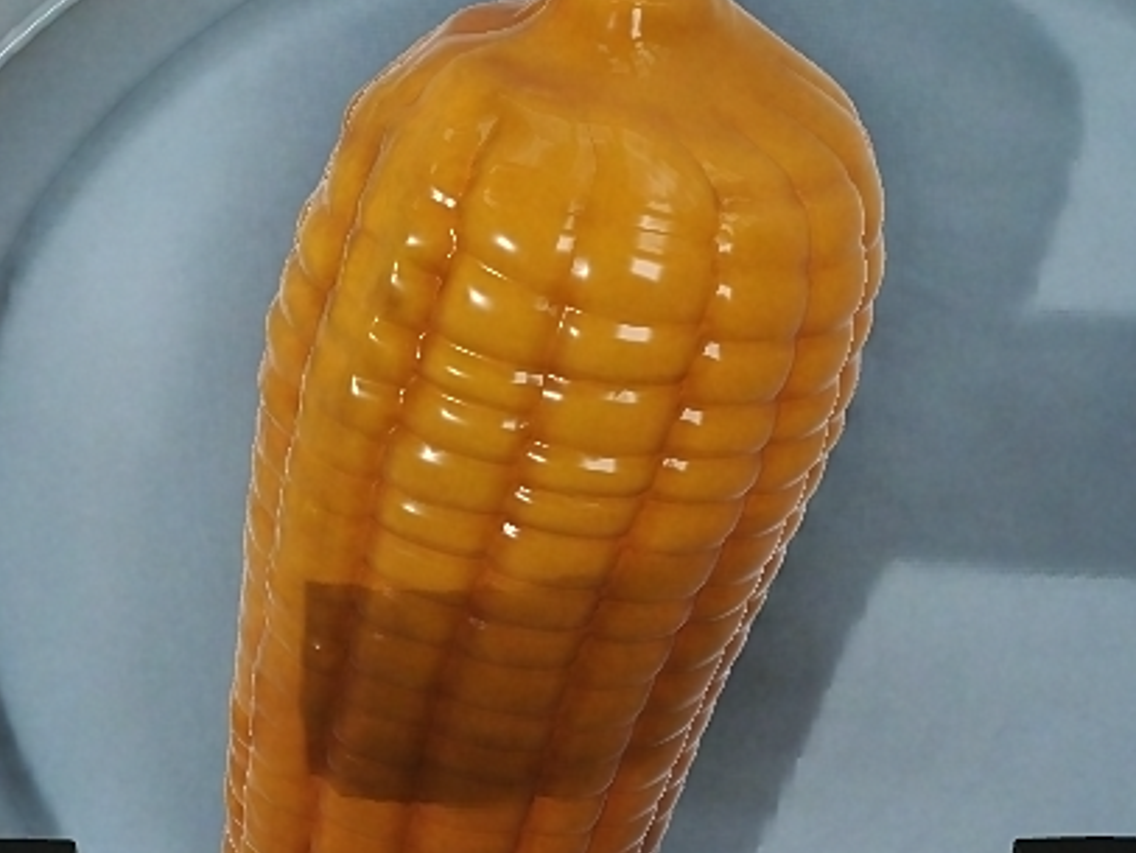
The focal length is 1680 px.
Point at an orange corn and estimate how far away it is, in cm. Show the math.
Position in the image: (449, 809)
Edges: (254, 444), (740, 650)
Size in pixels = √((740 - 254)² + (650 - 444)²) = 528 px
Actual size ≈ 4.3 cm
Distance = focal length · actual size / size in pixels = 1680 · 4.3 / 528 = 13.7 cm
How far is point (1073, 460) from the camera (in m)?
0.158
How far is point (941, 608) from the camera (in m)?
0.168
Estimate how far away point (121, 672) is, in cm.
18.9
